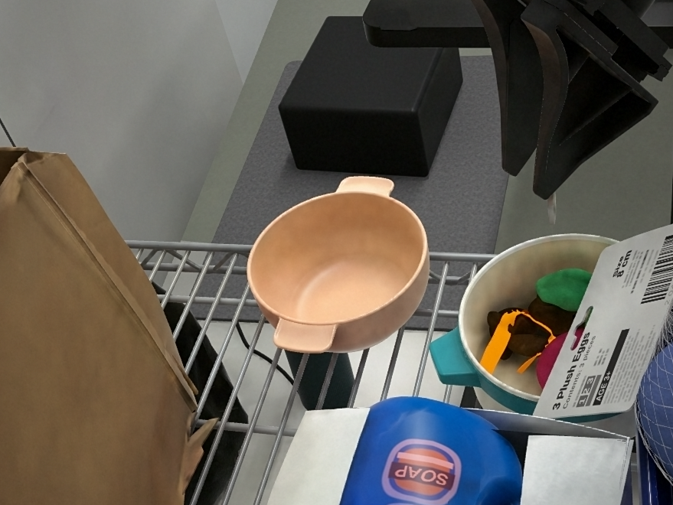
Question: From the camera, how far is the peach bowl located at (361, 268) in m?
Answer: 0.701 meters

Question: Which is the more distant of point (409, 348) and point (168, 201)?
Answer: Point (168, 201)

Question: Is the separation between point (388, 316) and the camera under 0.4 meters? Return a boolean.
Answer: False

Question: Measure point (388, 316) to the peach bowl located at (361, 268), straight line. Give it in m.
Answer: 0.093 meters

